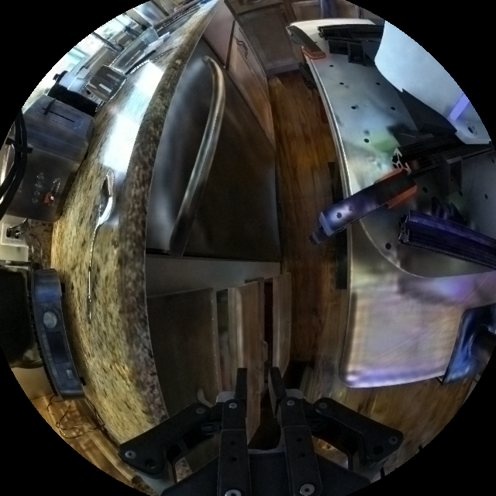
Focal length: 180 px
Query: I need to know whether pixel (139, 367) is less than 50 millimetres from the hand's fingertips.
Result: No
Query: Determine, in the wrist camera frame, whether the TCP must shift up or down to point straight at pixel (132, 212).
Result: Up
Query: How far is pixel (206, 245) laterally from where the fingertips are? Write numbers in words.
Result: Left eighty-one millimetres
Query: Relative to the hand, does pixel (132, 212) fall on the left or right?
Result: Left
